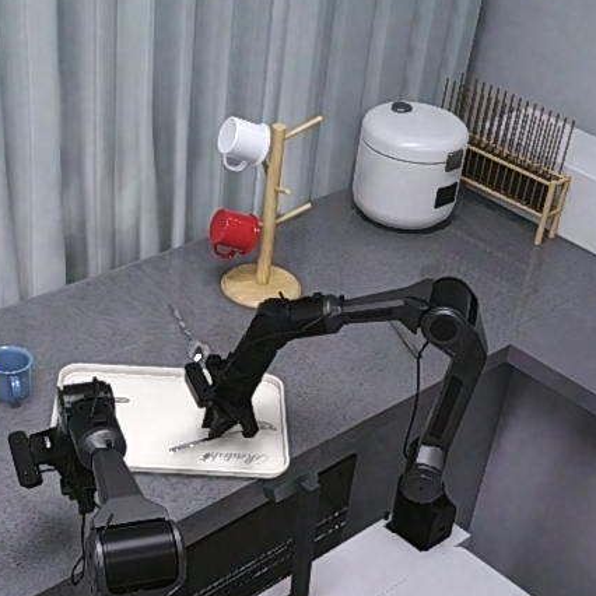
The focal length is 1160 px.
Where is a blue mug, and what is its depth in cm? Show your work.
Pixel: (6, 382)
Opposite edges: (9, 345), (9, 402)
Apparent span = 402 - 345 = 57 px
Actual span ≈ 9.4 cm
Depth = focal length · actual span / apparent span = 1160 · 9.4 / 57 = 191.3 cm
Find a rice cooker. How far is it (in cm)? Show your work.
Pixel: (403, 182)
Opposite edges: (399, 228), (419, 103)
Apparent span = √((419 - 399)² + (228 - 103)²) = 127 px
Actual span ≈ 26.3 cm
Depth = focal length · actual span / apparent span = 1160 · 26.3 / 127 = 240.2 cm
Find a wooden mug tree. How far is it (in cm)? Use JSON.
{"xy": [248, 281], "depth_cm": 219.6}
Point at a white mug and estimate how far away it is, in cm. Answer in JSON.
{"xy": [245, 143], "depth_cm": 197.6}
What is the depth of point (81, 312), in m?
2.08
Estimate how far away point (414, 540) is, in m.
1.82
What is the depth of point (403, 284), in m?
2.27
